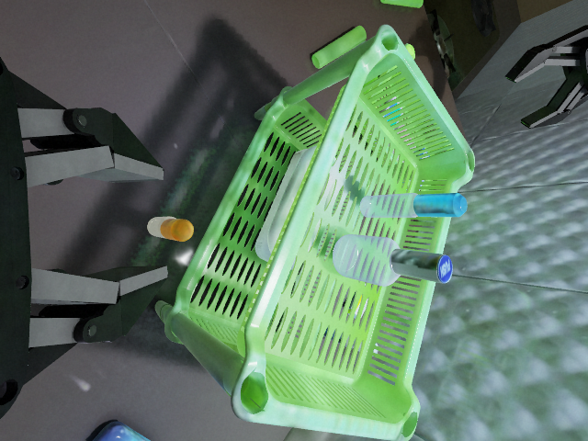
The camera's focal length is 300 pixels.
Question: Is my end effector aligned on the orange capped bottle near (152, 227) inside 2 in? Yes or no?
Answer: No.

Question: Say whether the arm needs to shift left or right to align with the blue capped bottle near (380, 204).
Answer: Right.

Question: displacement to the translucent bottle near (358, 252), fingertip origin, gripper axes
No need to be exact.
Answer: 5 in to the right / 1 in down / 4 in forward.

